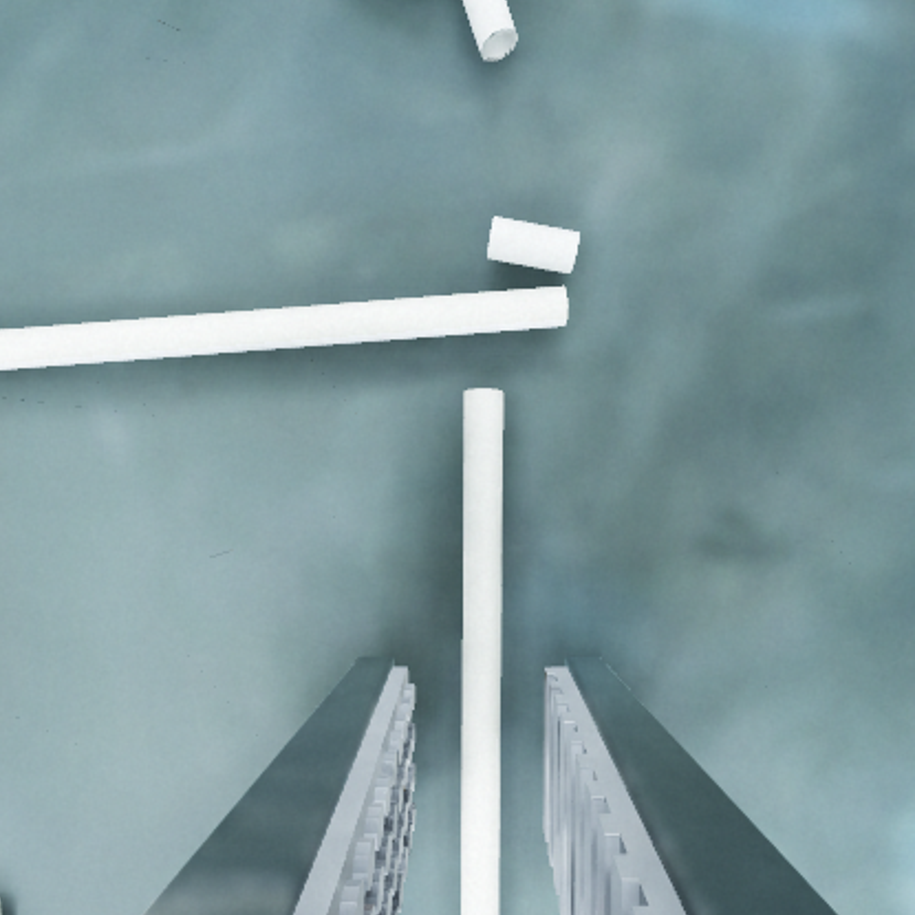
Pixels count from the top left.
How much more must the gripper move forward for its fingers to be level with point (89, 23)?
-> 0.9 cm
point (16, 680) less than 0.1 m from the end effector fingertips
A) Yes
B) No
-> A
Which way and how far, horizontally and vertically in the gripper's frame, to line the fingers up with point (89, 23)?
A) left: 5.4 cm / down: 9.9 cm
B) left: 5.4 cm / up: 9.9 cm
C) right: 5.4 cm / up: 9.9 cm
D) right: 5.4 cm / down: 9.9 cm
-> B
